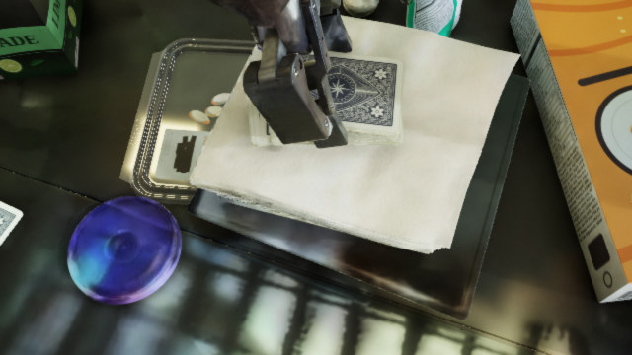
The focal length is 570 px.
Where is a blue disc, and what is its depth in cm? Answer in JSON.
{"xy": [105, 262], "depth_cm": 46.0}
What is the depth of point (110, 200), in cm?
48.3
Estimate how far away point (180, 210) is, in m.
0.484
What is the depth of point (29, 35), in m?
0.505
